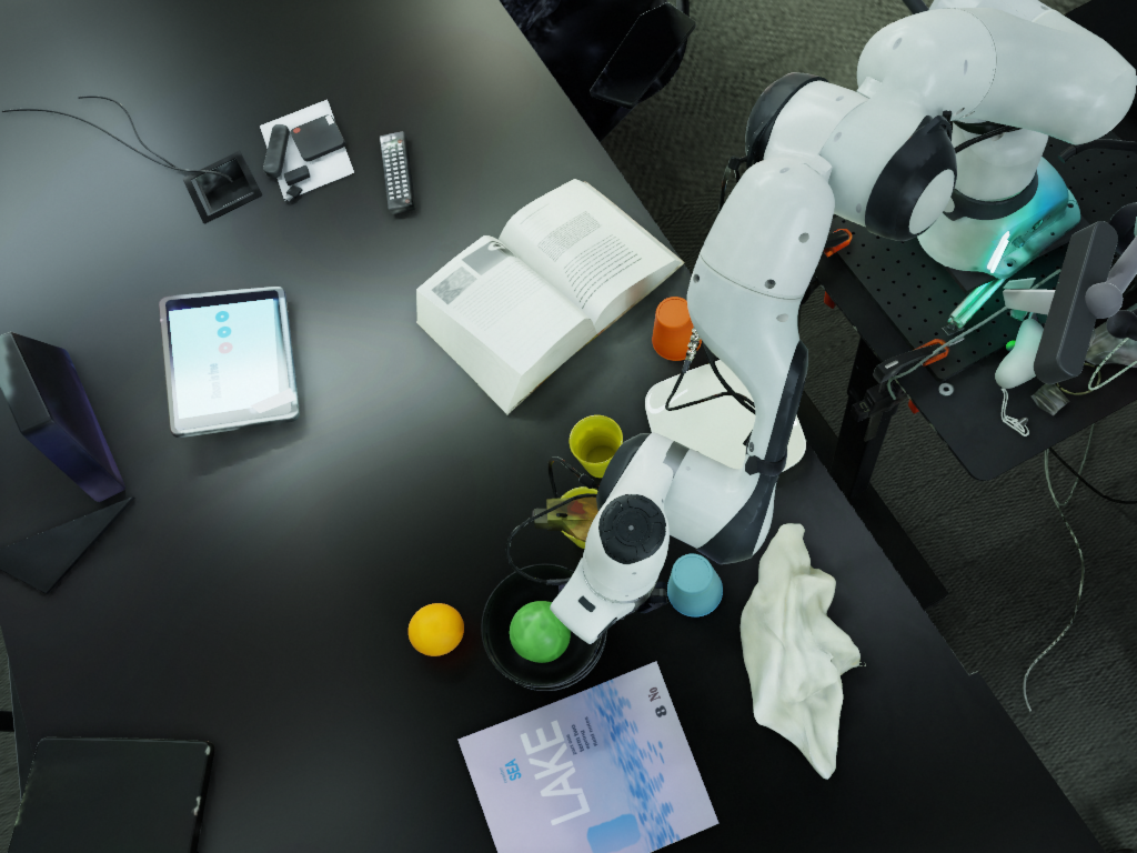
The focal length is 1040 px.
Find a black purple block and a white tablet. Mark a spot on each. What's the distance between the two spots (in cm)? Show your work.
Black purple block: at (62, 402), depth ~ 161.3 cm
White tablet: at (248, 361), depth ~ 169.5 cm
Offset in the image plane ~ 27.1 cm
Depth offset = 169.5 - 161.3 = 8.2 cm
Distance = sqrt(offset in the image plane**2 + depth offset**2) = sqrt(27.1**2 + 8.2**2) = 28.3 cm
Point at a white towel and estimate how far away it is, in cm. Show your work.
Location: (810, 661)
Edge pixels: (778, 529), (824, 778)
Apparent span = sqrt((824 - 778)**2 + (778 - 529)**2) = 253 px
Physical span ~ 32.9 cm
Depth = focal length * physical span / apparent span = 1040 * 32.9 / 253 = 135.2 cm
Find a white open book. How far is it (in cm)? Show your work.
Location: (582, 267)
Edge pixels: (453, 359), (625, 212)
Apparent span = sqrt((625 - 453)**2 + (359 - 212)**2) = 226 px
Physical span ~ 37.3 cm
Depth = focal length * physical span / apparent span = 1040 * 37.3 / 226 = 171.6 cm
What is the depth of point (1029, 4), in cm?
115.3
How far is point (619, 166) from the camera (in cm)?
271.1
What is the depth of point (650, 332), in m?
1.656
